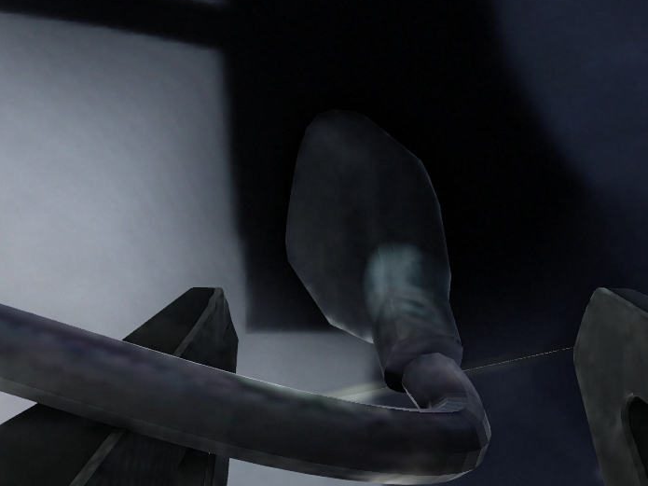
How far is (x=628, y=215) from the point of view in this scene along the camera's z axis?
0.322 ft

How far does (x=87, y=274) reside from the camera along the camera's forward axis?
4.13 inches

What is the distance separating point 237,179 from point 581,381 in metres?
0.060

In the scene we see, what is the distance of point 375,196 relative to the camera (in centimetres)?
7.3

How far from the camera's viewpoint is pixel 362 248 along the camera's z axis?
7.1cm

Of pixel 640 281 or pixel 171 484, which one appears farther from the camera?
pixel 640 281

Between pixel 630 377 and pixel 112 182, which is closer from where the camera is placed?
pixel 630 377

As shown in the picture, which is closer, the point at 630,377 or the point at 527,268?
the point at 630,377

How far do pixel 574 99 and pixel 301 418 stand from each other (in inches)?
2.77

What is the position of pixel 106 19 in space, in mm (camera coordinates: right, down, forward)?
(-31, -32, 82)

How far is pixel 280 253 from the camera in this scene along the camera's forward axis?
102 mm

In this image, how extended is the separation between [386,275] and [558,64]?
4.6cm

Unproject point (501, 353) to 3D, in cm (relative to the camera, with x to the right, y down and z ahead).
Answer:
(3.5, 2.2, 11.4)

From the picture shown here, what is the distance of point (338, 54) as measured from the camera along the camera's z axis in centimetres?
8.5

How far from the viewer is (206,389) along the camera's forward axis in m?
0.040

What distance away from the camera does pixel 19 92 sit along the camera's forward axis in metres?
0.088

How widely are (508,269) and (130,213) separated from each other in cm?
6.7

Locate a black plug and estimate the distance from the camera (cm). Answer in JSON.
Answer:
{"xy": [374, 185], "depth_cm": 7.4}
